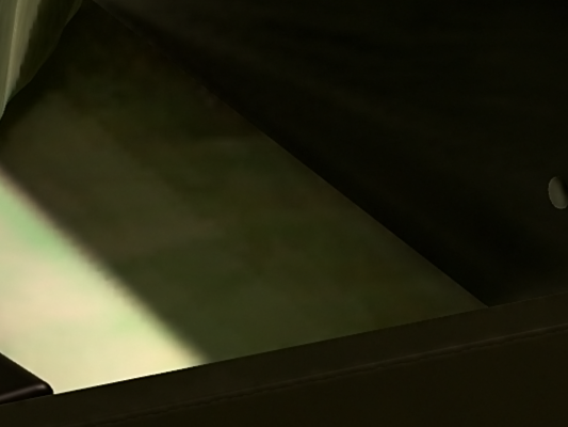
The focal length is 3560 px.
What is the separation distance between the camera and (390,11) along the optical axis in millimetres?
716

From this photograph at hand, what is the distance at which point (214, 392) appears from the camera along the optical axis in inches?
19.47

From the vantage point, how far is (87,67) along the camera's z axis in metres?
0.817

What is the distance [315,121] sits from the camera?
75.6 centimetres

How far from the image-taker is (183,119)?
788mm

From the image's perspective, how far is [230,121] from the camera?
787 mm

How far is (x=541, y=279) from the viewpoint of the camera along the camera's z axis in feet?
2.218

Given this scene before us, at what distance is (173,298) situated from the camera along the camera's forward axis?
70.0 centimetres
